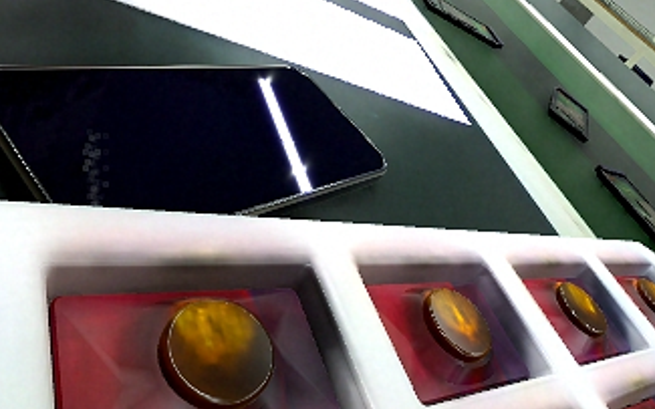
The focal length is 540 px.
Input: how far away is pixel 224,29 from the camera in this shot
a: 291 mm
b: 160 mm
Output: a
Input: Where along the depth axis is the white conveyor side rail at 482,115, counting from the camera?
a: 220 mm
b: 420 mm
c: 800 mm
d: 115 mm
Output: b
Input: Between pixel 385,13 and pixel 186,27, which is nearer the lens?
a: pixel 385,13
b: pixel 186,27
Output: b
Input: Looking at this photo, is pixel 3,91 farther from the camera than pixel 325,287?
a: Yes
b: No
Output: a
